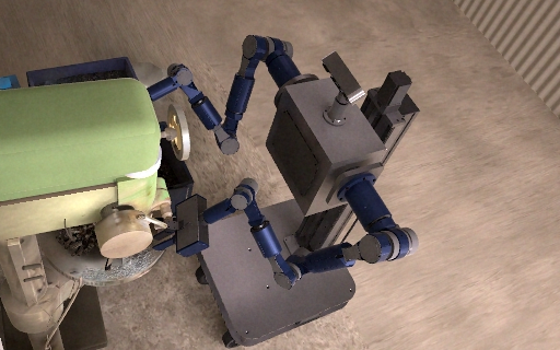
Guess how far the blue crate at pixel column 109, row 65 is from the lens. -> Approximately 233 cm.
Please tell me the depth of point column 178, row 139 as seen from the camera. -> Approximately 135 cm.
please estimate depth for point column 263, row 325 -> Approximately 209 cm.
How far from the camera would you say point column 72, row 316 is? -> Approximately 224 cm.
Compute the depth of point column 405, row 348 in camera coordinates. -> Approximately 256 cm.
